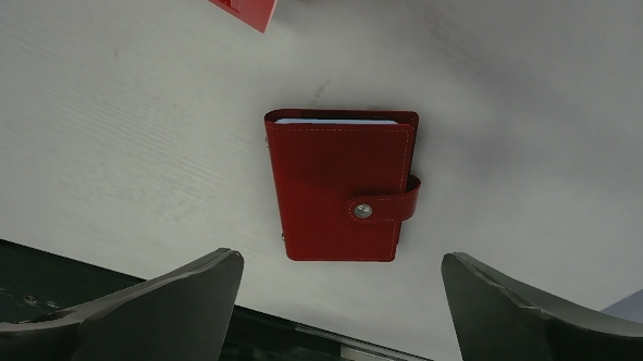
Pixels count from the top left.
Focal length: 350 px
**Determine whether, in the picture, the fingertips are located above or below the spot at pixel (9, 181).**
Below

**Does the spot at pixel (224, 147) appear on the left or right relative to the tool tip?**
Left

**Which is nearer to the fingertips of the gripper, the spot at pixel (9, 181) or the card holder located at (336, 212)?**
The card holder located at (336, 212)

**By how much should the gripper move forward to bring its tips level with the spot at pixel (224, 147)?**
About 0.070m

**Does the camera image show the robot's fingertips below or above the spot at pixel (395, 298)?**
Above

